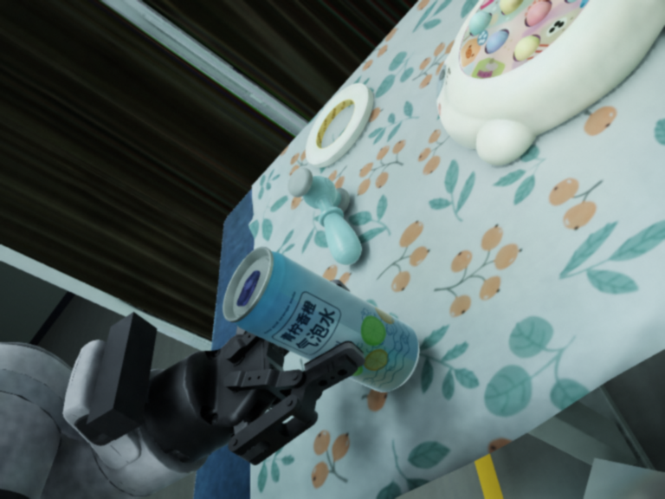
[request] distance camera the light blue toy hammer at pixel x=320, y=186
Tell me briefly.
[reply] Close to 62.9 cm.
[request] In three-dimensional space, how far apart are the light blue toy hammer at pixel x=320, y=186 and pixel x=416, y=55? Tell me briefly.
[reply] Around 22.3 cm.
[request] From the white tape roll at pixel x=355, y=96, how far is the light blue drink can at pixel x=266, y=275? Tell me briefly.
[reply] About 46.1 cm apart.
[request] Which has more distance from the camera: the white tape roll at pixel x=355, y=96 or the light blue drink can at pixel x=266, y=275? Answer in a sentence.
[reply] My answer is the white tape roll.
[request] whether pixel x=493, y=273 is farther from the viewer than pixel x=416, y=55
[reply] No
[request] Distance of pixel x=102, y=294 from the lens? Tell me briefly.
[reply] Roughly 105.6 cm from the viewpoint.
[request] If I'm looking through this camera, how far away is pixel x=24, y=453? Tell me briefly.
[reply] Somewhere near 38.8 cm.
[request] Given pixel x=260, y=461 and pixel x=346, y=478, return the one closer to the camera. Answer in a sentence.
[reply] Pixel x=260, y=461 is closest.
